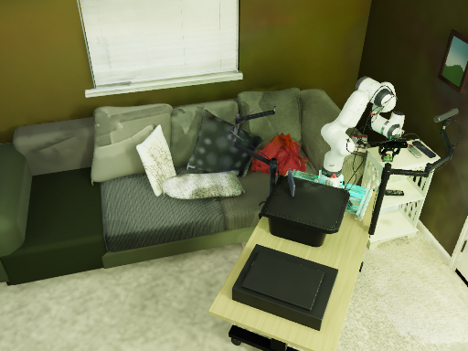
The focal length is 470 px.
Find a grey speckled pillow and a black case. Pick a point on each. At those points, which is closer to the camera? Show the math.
Grey speckled pillow: pixel (225, 184), depth ≈ 339.4 cm
Black case: pixel (301, 215), depth ≈ 245.9 cm
Comparison: 245.9 < 339.4
Answer: black case
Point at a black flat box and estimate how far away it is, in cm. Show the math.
Position in the image: (312, 285)
Edges: (241, 271), (329, 300)
Size in the image = √((329 − 241)² + (300 − 271)²) = 93 px
Physical size ≈ 44.2 cm
Depth = focal length × physical size / size in the image = 470 × 44.2 / 93 = 223.4 cm
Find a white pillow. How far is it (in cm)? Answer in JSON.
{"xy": [155, 162], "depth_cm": 336.2}
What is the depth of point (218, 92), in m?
3.99
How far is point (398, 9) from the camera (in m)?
3.52
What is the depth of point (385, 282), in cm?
326.1
